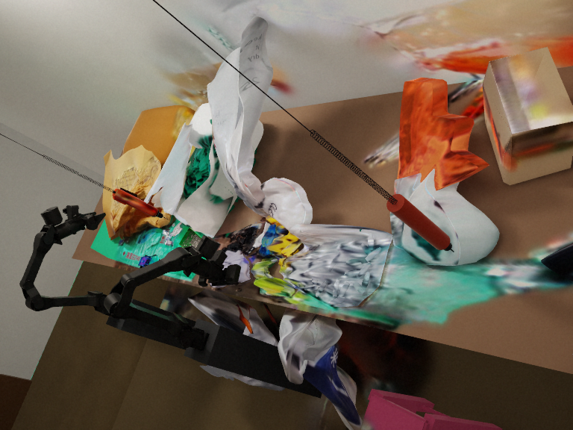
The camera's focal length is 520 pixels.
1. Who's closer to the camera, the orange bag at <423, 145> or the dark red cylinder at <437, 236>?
the dark red cylinder
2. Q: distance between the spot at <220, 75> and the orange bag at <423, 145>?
approx. 0.78 metres
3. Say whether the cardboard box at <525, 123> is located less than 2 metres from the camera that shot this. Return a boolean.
true
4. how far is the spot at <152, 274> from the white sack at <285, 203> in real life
approx. 0.48 metres
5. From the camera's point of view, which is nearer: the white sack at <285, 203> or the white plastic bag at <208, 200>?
the white sack
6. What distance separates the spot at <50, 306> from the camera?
approx. 2.08 metres
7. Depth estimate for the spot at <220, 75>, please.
approx. 1.84 metres
